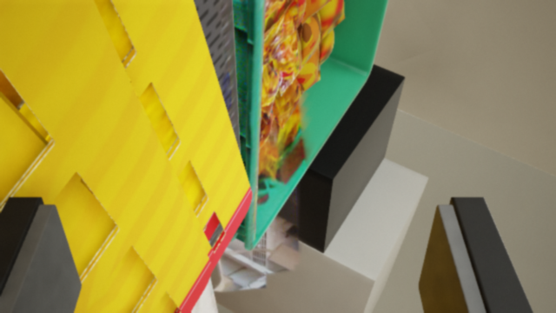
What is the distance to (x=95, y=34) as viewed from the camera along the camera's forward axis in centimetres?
13.8

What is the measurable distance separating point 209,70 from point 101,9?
0.211ft

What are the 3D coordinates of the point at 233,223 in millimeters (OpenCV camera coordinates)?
(-23, 34, 311)

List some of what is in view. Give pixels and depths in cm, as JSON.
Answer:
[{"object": "yellow card", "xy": [136, 196], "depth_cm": 19.1}]

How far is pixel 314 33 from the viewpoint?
818 millimetres

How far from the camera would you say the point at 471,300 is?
0.345ft

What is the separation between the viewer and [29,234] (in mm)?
117

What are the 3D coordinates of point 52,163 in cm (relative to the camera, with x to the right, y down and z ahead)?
(-5.3, 0.2, 14.4)

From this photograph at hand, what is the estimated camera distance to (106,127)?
15.9cm

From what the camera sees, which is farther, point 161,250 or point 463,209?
point 161,250

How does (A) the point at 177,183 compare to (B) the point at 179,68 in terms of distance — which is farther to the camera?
(A) the point at 177,183

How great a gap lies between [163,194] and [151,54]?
0.056 metres

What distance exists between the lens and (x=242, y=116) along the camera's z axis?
609 mm

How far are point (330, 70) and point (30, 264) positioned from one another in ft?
2.981

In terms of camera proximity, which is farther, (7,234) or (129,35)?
(129,35)

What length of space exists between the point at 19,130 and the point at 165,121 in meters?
0.073

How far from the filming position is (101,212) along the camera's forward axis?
0.184 meters

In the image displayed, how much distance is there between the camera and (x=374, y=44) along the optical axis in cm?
94.8
